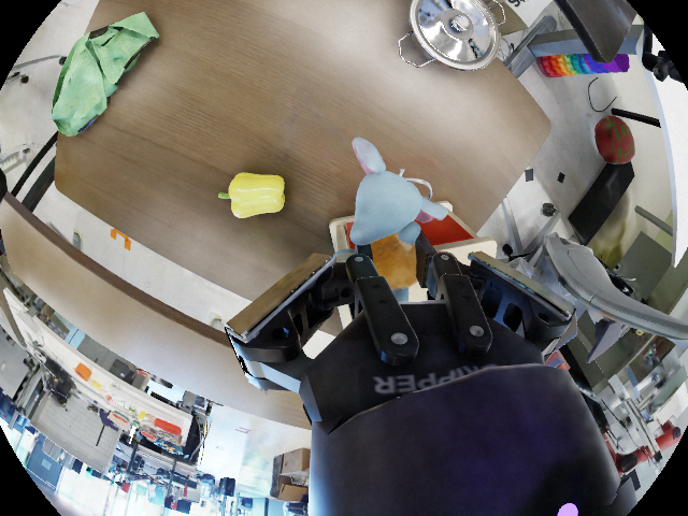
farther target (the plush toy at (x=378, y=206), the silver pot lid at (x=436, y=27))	The silver pot lid.
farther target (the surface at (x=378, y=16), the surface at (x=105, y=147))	The surface at (x=105, y=147).
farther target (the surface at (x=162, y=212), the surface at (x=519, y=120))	The surface at (x=162, y=212).
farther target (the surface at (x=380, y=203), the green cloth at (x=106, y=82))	The green cloth at (x=106, y=82).
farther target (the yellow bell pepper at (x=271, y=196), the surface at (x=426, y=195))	The surface at (x=426, y=195).
